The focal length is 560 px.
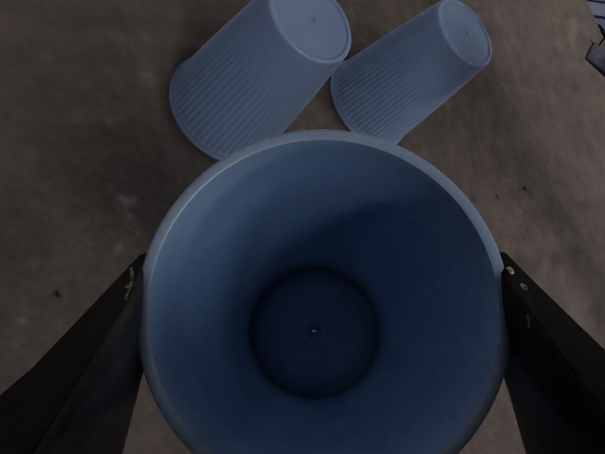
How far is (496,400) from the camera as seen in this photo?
1.479 ft

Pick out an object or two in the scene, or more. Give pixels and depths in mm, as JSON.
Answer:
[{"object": "blue cup", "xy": [276, 350], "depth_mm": 221}]

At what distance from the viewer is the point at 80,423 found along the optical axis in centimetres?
9.8

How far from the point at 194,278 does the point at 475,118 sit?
1.557 ft

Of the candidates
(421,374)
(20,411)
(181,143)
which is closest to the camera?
(20,411)

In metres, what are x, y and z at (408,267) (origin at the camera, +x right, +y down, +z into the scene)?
(0.033, 0.013, 0.175)

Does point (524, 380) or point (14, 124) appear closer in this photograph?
point (524, 380)

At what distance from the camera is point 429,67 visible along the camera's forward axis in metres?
0.391

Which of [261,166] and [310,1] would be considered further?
[310,1]

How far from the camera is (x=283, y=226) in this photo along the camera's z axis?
0.182m

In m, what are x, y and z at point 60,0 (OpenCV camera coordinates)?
(-0.149, -0.139, 0.343)

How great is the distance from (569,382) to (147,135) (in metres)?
0.299

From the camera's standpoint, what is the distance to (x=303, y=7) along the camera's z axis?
305 millimetres

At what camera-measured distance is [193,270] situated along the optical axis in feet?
0.490

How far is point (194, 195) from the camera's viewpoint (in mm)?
129

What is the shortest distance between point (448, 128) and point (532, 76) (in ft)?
0.668

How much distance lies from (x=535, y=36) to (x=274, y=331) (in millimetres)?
629

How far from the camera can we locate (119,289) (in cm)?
11.9
